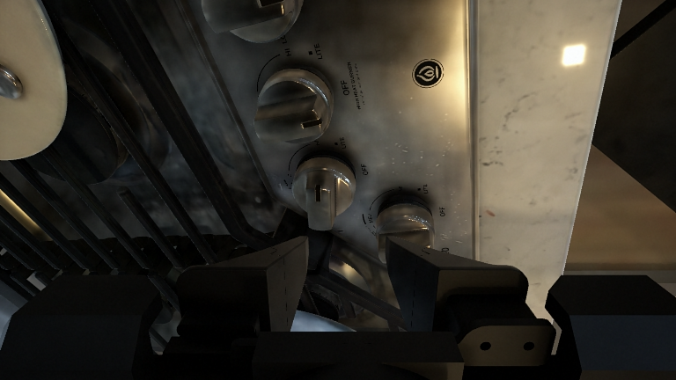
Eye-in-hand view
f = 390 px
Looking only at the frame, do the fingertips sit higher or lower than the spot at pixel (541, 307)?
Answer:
The fingertips are higher in the frame.
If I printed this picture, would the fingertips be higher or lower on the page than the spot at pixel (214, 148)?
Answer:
The fingertips are lower in the picture.
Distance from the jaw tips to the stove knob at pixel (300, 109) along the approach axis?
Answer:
Still 3.0 cm.
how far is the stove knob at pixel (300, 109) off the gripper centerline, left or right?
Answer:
Roughly 2.4 cm left for the stove knob at pixel (300, 109).
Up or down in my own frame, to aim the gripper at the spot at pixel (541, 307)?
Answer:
To aim directly at the spot at pixel (541, 307), the end effector must shift, in its own frame, down.
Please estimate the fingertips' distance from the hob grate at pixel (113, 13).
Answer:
The hob grate at pixel (113, 13) is 16.0 cm away.
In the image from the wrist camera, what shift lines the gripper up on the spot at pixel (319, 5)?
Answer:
About 1.4 cm left and 11.2 cm up.
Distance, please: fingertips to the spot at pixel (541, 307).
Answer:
The spot at pixel (541, 307) is 25.9 cm away.
